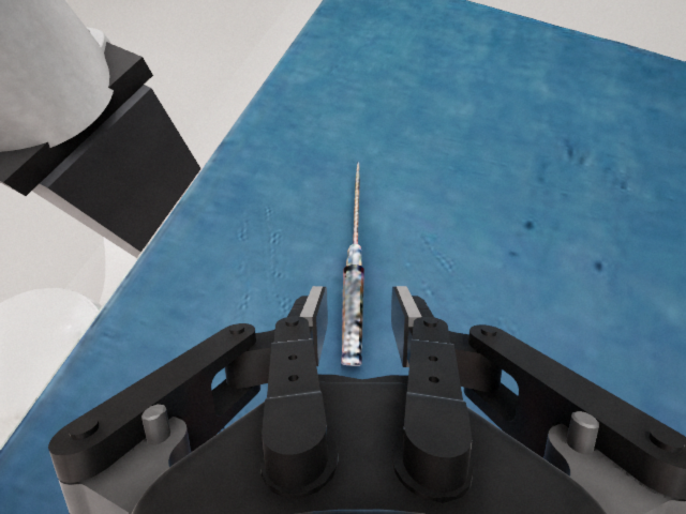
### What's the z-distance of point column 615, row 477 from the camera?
6.5 centimetres

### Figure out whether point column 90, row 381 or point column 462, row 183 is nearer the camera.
point column 90, row 381

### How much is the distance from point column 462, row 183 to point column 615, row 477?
25.9 centimetres

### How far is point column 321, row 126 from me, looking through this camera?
31.3 centimetres

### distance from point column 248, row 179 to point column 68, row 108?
16.1 centimetres

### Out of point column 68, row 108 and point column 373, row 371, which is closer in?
point column 373, row 371

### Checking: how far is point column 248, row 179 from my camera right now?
28.8 centimetres

